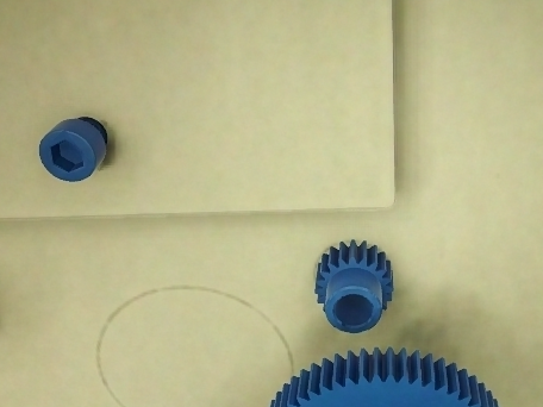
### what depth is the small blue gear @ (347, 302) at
20.5 centimeters.

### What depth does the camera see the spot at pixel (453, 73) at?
18.2 centimeters.

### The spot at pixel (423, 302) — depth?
21.3 centimeters.

